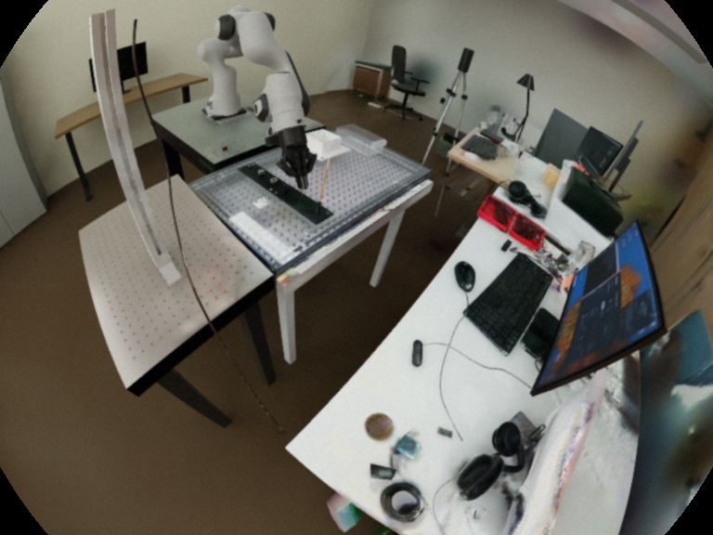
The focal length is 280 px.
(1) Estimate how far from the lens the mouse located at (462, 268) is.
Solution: 77.4 cm
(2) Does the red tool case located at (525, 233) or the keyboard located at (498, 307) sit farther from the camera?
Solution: the red tool case
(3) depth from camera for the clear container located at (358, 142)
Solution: 105.4 cm
